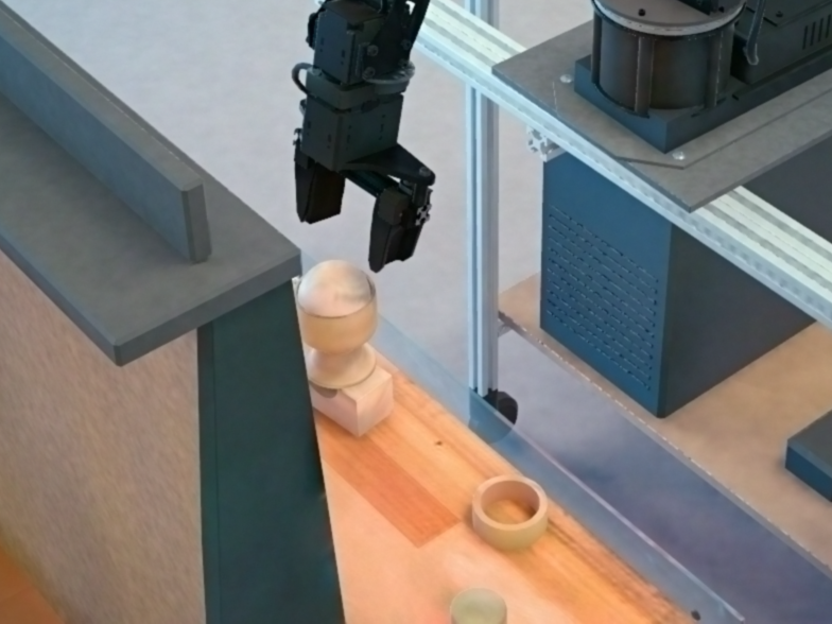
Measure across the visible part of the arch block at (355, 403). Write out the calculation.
Real span ≈ 4.4 cm
Endpoints: (320, 410), (392, 396)
Span in pixels = √((392 − 320)² + (410 − 396)²) = 73 px
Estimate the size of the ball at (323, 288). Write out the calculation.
Real span ≈ 3.9 cm
Endpoints: (299, 288), (370, 288)
Span in pixels = 370 − 299 = 71 px
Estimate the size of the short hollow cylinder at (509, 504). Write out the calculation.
Real span ≈ 4.3 cm
Endpoints: (509, 474), (509, 549)
Span in pixels = 549 − 474 = 75 px
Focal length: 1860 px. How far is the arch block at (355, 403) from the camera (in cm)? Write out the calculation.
Depth = focal length × real span ÷ span in pixels = 1860 × 4.4 ÷ 73 = 112.1 cm
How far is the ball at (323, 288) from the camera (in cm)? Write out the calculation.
Depth = focal length × real span ÷ span in pixels = 1860 × 3.9 ÷ 71 = 102.2 cm
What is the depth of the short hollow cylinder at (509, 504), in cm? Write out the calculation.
Depth = focal length × real span ÷ span in pixels = 1860 × 4.3 ÷ 75 = 106.6 cm
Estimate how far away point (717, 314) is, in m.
1.560
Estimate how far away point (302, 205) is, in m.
1.037
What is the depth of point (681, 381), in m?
1.576
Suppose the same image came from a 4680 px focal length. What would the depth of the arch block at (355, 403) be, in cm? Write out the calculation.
Depth = focal length × real span ÷ span in pixels = 4680 × 4.4 ÷ 73 = 282.1 cm
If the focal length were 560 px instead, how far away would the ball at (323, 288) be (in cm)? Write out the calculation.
Depth = focal length × real span ÷ span in pixels = 560 × 3.9 ÷ 71 = 30.8 cm
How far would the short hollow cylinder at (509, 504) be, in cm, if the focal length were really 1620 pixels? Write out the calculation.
Depth = focal length × real span ÷ span in pixels = 1620 × 4.3 ÷ 75 = 92.9 cm
